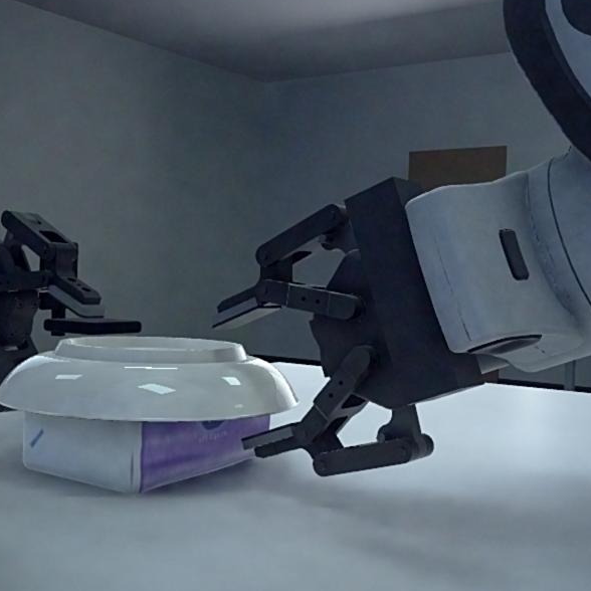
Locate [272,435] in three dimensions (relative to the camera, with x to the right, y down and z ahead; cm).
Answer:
(-1.2, 7.6, 47.4)

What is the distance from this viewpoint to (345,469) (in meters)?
0.45

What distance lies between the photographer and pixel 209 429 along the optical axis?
0.51 meters

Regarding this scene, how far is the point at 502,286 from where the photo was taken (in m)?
0.34

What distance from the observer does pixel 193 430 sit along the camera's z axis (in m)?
0.50

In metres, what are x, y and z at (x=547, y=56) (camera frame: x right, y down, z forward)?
(0.096, -0.091, 0.334)

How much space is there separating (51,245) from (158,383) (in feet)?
0.56

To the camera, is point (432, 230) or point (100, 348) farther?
point (100, 348)

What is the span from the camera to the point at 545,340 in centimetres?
35.9

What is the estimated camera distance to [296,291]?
459 mm

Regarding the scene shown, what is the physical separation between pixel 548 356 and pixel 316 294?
0.13m

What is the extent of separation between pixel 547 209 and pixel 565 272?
0.090 ft

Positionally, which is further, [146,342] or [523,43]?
[146,342]

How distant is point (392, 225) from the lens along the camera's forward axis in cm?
35.8

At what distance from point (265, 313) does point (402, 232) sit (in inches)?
6.32

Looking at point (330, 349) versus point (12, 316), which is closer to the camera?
point (330, 349)

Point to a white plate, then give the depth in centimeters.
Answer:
(241, 382), 48.8 centimeters

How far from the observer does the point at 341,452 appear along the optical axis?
1.470 feet
